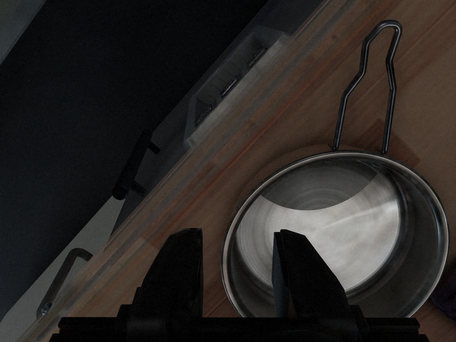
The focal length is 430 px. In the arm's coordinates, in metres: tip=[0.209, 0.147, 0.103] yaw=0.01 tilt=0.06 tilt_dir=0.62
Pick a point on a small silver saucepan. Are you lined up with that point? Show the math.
Small silver saucepan: at (387, 252)
Where the gripper would land: (235, 228)
Offset right in the image ~ 0.079 m
Offset up in the image ~ -0.030 m
Image right, in the arm's axes = (cos(yaw), sin(yaw)) = (cos(0.01), sin(0.01)) = (1.000, 0.010)
Image up, in the arm's axes = (-sin(yaw), cos(yaw)) = (-0.010, 1.000)
Move = offset right * image right + offset up * image up = 0.079 * (1.000, 0.010) + (-0.030) * (-0.010, 1.000) = (0.079, -0.029) m
Goal = tip + move = (0.209, 0.147) + (0.079, -0.029) = (0.288, 0.118) m
Distance to move = sqrt(0.079**2 + (-0.029)**2) = 0.084 m
Lined up (within 0.02 m)? 0.084 >= 0.02, so no
